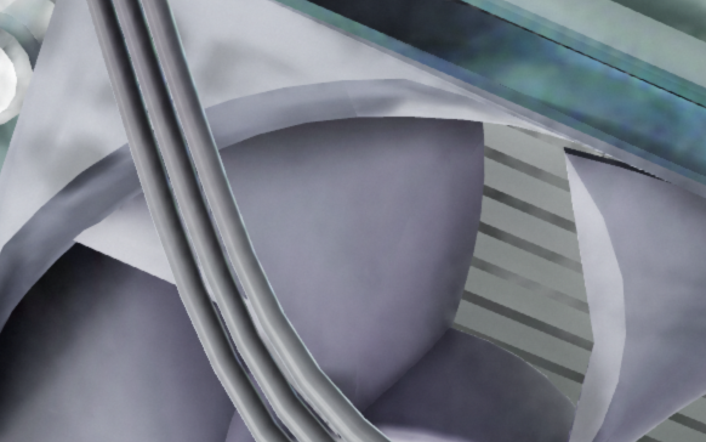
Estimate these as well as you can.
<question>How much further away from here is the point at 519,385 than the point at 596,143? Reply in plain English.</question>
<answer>2.2 centimetres more distance.</answer>
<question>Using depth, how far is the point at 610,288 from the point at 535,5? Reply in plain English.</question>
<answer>About 4.0 centimetres, straight-line.</answer>
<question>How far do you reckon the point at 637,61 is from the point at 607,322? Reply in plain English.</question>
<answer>Roughly 2.8 centimetres.</answer>
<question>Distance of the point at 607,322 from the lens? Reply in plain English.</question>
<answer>About 9.3 centimetres.</answer>
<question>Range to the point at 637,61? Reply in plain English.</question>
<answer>The depth is 11.3 centimetres.</answer>
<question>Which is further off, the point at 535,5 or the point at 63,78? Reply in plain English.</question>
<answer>The point at 535,5 is deeper.</answer>
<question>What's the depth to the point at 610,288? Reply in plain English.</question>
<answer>9.2 centimetres or so.</answer>
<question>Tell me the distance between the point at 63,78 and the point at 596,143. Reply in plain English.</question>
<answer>It's about 3.3 centimetres.</answer>
